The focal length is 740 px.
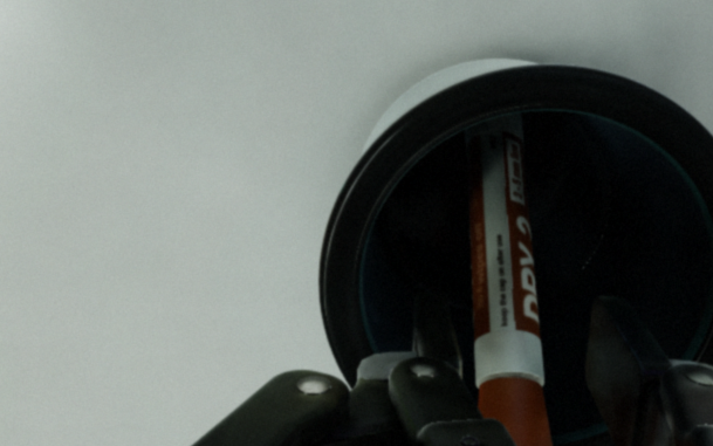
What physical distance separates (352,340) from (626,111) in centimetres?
8.2

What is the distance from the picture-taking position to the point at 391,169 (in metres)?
0.17

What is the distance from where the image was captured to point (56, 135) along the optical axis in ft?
0.86

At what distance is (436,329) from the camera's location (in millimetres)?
148

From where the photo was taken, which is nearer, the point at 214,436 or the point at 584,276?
the point at 214,436

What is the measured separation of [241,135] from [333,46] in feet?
0.14

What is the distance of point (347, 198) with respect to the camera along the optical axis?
0.17 m

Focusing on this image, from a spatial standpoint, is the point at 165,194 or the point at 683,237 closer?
the point at 683,237

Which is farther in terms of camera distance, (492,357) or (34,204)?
(34,204)

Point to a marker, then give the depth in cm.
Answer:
[493,300], 18.7 cm

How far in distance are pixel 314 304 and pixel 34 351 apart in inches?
4.25

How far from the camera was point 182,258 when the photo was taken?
0.27 m

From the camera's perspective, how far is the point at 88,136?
0.856 feet

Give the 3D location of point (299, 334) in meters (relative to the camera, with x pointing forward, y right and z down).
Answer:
(0.278, -0.021, 0.042)

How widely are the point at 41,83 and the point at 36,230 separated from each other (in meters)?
0.05

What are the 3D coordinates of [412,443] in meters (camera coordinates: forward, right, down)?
(0.108, 0.008, 0.032)

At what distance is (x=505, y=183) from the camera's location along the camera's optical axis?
20.5cm

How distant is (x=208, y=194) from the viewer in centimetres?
26.5
